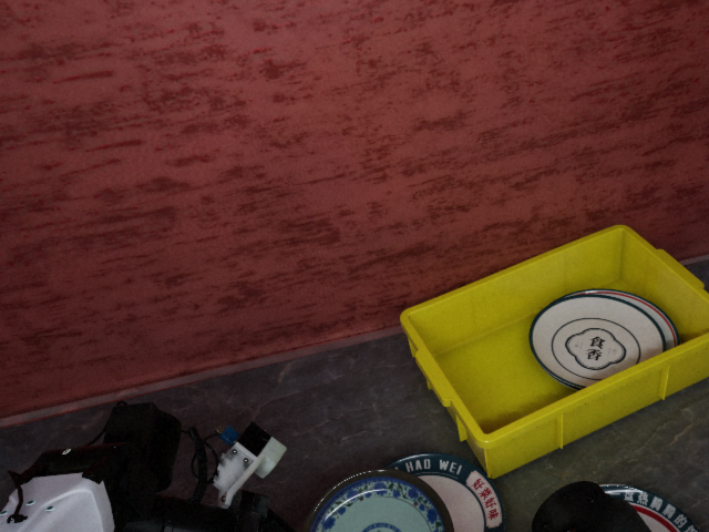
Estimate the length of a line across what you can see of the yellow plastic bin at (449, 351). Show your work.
True size ≈ 24.7 cm
Edge pixels: (538, 256), (613, 422)
Apparent size = √((613 - 538)² + (422 - 256)²) = 182 px
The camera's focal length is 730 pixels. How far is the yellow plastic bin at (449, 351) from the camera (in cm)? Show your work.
Distance from the camera = focal length · true size / apparent size = 730 · 24.7 / 182 = 99.1 cm
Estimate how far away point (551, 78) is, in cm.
90.7
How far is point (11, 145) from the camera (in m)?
0.827
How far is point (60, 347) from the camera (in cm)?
103.0
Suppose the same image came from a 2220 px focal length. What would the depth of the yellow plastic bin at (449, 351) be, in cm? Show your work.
Distance from the camera = focal length · true size / apparent size = 2220 · 24.7 / 182 = 301.3 cm
